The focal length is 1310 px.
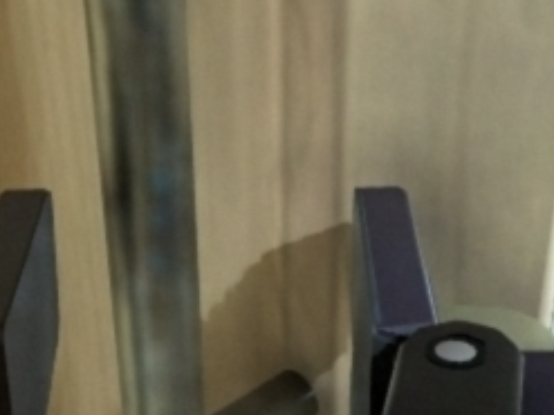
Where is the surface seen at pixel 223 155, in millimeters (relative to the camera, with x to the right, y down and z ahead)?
(-8, -8, 200)

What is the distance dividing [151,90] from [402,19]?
3.2cm

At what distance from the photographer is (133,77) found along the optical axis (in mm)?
150

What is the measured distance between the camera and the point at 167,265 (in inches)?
6.57

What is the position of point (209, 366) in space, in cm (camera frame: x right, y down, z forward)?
(-1.2, 2.8, 23.0)

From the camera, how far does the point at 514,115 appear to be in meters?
0.15

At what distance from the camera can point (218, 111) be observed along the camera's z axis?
0.642ft

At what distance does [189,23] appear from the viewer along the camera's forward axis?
0.631 ft

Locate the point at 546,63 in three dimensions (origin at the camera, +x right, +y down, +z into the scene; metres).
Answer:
(0.029, -0.016, 0.144)

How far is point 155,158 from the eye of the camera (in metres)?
0.16

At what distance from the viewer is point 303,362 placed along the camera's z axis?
0.21 metres

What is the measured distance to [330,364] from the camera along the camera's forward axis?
20.1cm

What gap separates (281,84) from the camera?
182mm
